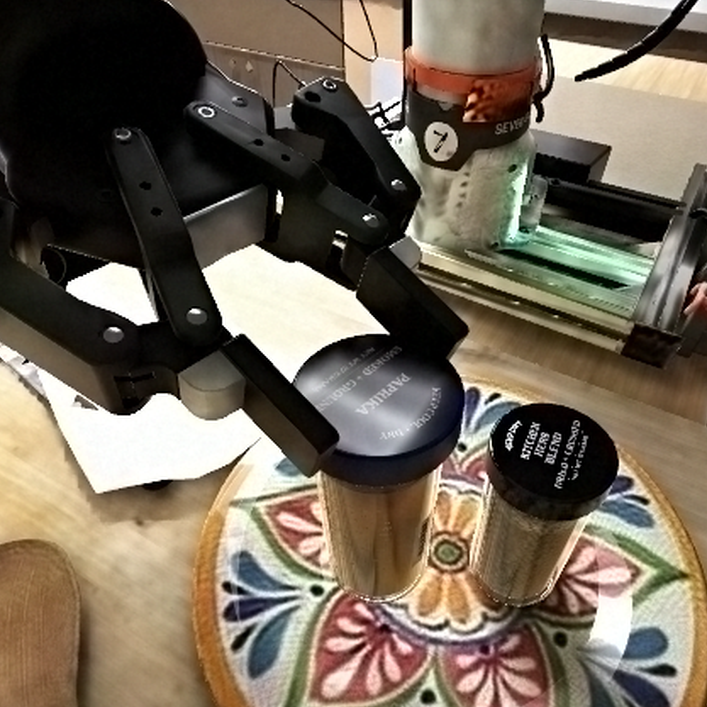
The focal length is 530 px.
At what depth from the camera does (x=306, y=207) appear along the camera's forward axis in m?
0.163

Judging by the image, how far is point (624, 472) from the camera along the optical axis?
303 millimetres

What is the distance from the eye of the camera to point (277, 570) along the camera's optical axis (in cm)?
27.1

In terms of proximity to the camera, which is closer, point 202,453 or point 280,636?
point 280,636

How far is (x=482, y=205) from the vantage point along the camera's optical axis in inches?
20.98

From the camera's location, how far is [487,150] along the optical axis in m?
0.501

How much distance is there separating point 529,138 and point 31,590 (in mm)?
570

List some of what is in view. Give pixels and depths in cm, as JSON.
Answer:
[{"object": "herb jar", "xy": [502, 534], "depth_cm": 21.8}, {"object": "wooden spoon", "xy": [22, 645], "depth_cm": 25.5}]

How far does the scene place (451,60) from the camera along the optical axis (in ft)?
1.509

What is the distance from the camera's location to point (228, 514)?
29.2cm

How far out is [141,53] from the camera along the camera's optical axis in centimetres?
16.7

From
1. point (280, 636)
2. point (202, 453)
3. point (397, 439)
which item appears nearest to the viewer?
point (397, 439)

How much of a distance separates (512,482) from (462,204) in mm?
394

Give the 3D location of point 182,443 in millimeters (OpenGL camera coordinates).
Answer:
(-108, -60, -343)

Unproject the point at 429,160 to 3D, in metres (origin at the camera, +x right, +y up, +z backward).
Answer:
(0.077, 0.180, -0.517)

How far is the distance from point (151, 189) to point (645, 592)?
282mm

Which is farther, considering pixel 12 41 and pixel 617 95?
pixel 617 95

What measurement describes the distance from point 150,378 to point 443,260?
0.450m
